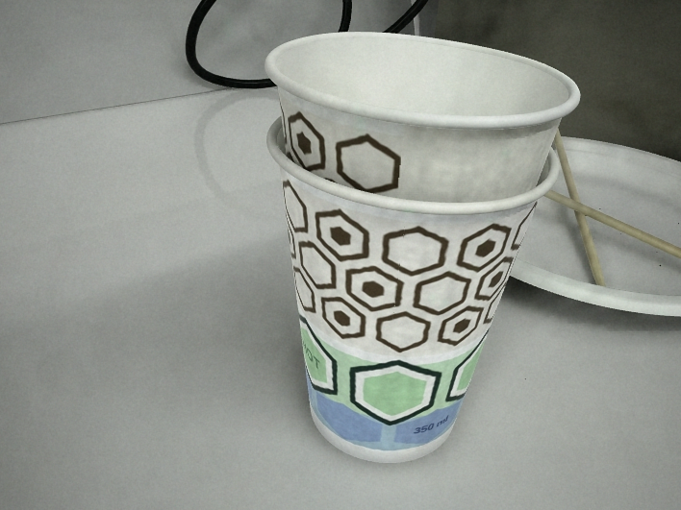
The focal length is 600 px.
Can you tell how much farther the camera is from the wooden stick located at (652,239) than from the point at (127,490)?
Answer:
Depth difference is 5.0 inches.
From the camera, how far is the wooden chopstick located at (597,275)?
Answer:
Estimated at 12.5 inches.
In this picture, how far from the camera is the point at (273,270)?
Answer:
Maybe 12.7 inches.
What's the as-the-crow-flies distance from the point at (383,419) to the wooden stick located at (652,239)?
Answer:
Straight line: 8.8 inches.
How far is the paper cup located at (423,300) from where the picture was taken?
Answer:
6.6 inches or so.
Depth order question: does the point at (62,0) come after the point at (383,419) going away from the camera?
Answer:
Yep
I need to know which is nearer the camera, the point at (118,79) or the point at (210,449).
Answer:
Pretty sure it's the point at (210,449).
